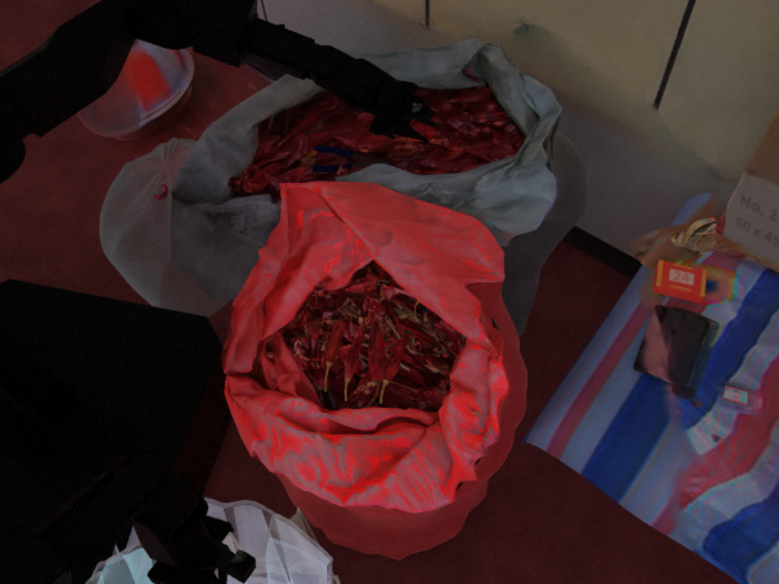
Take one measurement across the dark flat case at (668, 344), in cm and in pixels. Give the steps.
Real size: about 10.1 cm
Edge pixels: (643, 336), (699, 355)
Size in the image = sqrt((699 - 643)^2 + (355 - 336)^2) = 59 px
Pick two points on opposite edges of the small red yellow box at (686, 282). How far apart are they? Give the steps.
Real size: about 9.2 cm
Edge pixels: (654, 275), (705, 287)
Size in the image = sqrt((705 - 654)^2 + (287 - 275)^2) = 52 px
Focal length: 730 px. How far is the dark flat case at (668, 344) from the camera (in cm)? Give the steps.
Distance = focal length * real size / size in the image = 730 * 10.1 / 59 = 125.0 cm
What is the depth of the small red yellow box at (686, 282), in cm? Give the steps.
Distance = focal length * real size / size in the image = 730 * 9.2 / 52 = 129.2 cm
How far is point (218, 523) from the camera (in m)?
0.98
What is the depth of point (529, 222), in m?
1.23
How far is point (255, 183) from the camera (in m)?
1.32
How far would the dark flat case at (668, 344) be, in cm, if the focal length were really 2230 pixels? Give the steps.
Distance = focal length * real size / size in the image = 2230 * 10.1 / 59 = 381.7 cm
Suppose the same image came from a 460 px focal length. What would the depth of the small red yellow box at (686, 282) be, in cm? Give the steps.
Distance = focal length * real size / size in the image = 460 * 9.2 / 52 = 81.4 cm
